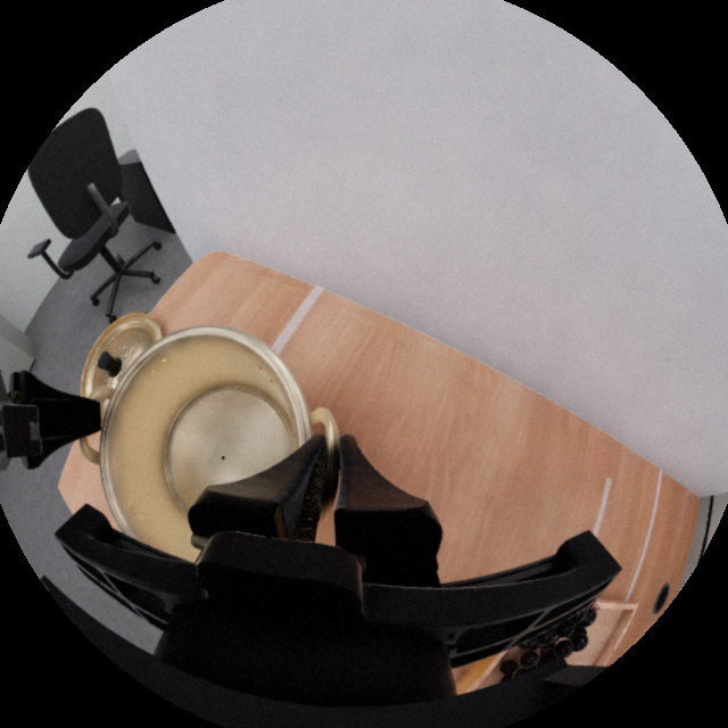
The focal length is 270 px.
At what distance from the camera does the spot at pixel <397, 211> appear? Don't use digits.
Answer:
seventeen centimetres
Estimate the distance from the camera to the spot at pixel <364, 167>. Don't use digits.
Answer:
fifteen centimetres
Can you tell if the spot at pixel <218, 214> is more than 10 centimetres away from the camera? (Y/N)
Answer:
Y
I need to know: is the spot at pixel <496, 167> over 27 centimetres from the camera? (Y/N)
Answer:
N
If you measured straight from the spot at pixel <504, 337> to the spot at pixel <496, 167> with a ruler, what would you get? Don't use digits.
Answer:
sixteen centimetres
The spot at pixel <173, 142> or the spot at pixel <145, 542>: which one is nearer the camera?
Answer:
the spot at pixel <145, 542>
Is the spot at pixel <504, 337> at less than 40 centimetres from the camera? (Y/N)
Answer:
Y
